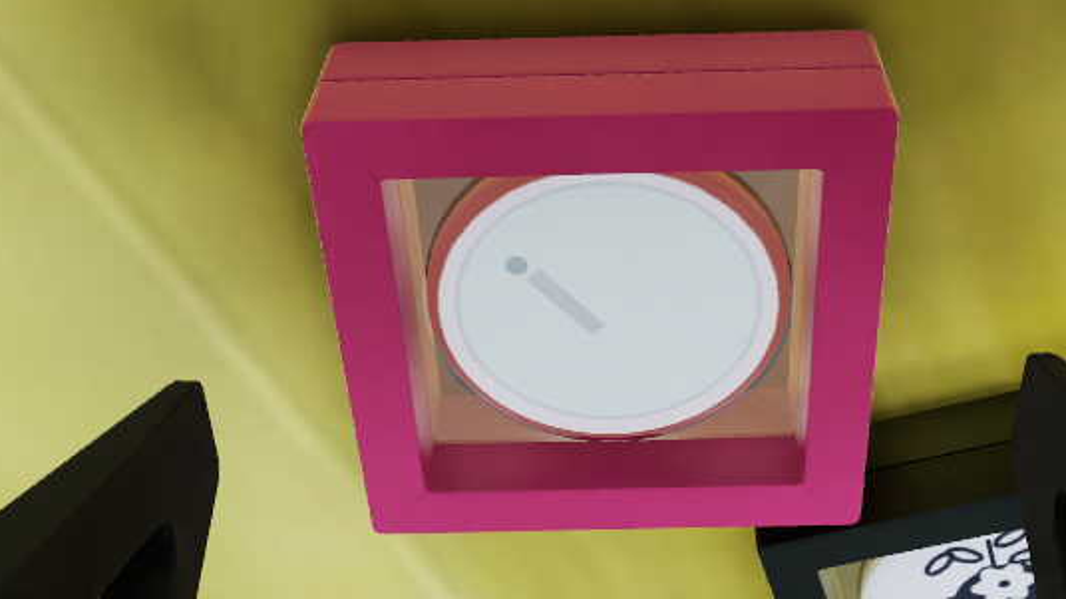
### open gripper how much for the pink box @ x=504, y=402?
About 2.6 in, judging by the image.

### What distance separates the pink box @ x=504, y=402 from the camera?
About 7.1 in.

